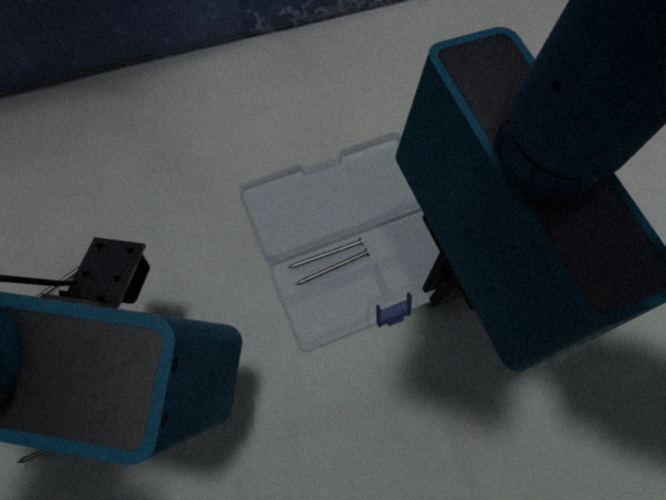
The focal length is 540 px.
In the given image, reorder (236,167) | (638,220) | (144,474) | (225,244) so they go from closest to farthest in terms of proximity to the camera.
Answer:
(638,220) < (144,474) < (225,244) < (236,167)

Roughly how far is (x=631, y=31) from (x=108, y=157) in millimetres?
387

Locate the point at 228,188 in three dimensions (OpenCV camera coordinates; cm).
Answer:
(-8.1, -4.8, 42.1)

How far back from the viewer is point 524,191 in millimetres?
217

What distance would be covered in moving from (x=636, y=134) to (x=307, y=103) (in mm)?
318

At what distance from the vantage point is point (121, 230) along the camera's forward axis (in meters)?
0.41

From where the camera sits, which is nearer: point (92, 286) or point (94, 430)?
point (94, 430)

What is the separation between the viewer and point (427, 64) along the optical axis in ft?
0.81

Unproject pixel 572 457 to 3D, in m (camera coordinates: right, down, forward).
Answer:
(0.153, 0.133, 0.345)

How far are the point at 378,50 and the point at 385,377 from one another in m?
0.29

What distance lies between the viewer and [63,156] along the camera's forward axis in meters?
0.43

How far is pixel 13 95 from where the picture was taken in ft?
1.49

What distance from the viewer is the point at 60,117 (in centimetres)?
44.6

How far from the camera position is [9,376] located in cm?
17.3

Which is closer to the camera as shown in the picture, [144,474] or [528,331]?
[528,331]

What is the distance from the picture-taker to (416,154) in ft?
0.94

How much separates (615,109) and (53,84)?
0.45 m
